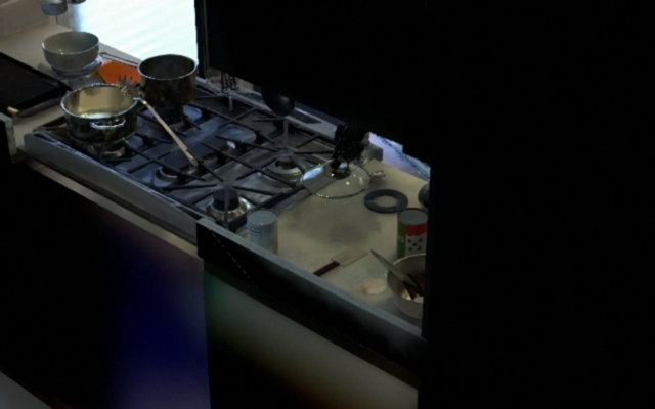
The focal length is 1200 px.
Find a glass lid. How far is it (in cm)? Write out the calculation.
Pixel: (320, 181)
Edge pixels: (303, 174), (370, 184)
Size in the image = √((370 − 303)² + (184 − 174)²) = 68 px
Physical size ≈ 17.6 cm
Distance from the camera = focal length × physical size / size in the image = 1200 × 17.6 / 68 = 310.6 cm
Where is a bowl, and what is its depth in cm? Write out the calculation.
Pixel: (63, 47)
Edge pixels: (42, 50), (99, 50)
Size in the image = 99 − 42 = 57 px
Physical size ≈ 16.9 cm
Distance from the camera = focal length × physical size / size in the image = 1200 × 16.9 / 57 = 355.8 cm
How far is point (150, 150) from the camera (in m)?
3.414
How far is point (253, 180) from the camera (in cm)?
327.2
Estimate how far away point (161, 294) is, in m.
3.144
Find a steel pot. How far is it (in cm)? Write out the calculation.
Pixel: (113, 123)
Edge pixels: (65, 118), (136, 110)
Size in the image = √((136 − 65)² + (118 − 110)²) = 71 px
Physical size ≈ 19.3 cm
Distance from the camera = focal length × physical size / size in the image = 1200 × 19.3 / 71 = 326.2 cm
